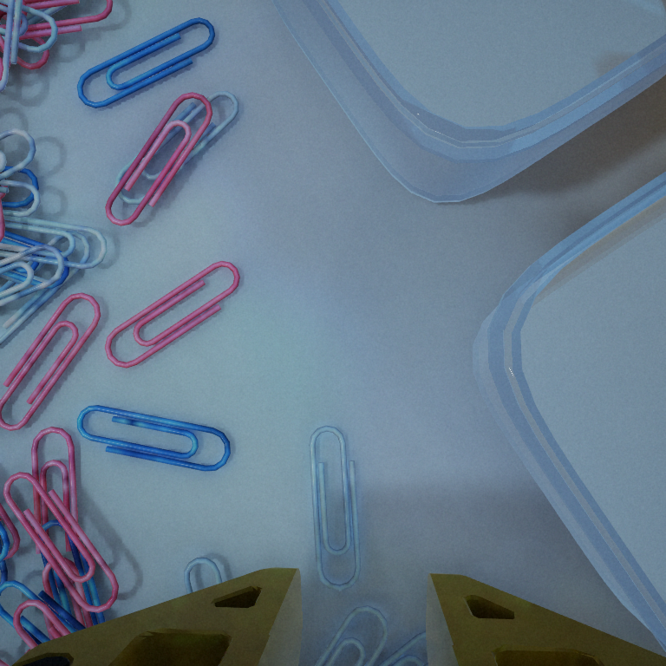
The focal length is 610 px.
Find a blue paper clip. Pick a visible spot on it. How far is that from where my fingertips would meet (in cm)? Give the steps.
Where the fingertips would meet: at (360, 597), depth: about 9.2 cm
Blue paper clip: at (193, 21), depth: about 12.6 cm
Ahead = object depth - fingertip depth = 12.6 - 9.2 = 3.4 cm
Right of the fingertips: about -3.3 cm
Down from the fingertips: about -10.4 cm
Distance = sqrt(ahead^2 + right^2 + down^2) = sqrt(3.4^2 + (-3.3)^2 + (-10.4)^2) = 11.4 cm
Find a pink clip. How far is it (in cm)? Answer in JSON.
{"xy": [203, 272], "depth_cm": 12.2}
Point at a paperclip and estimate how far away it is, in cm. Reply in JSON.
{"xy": [345, 510], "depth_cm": 11.8}
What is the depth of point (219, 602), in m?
0.079
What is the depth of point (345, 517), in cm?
11.8
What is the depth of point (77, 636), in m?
0.069
